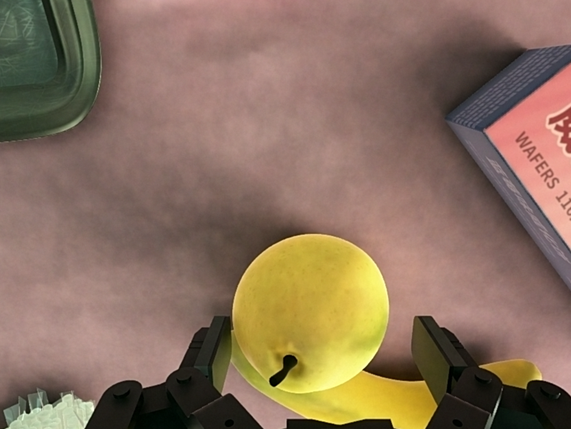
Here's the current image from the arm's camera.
the yellow pear at (320, 301) depth value: 0.137 m.
depth reading for the spot at pixel (476, 323): 0.220 m.
closer to viewer the spot at pixel (55, 305) vs the spot at pixel (90, 132): The spot at pixel (90, 132).
estimated depth of the spot at pixel (10, 15): 0.162 m.
the spot at pixel (324, 111) camera depth: 0.178 m.
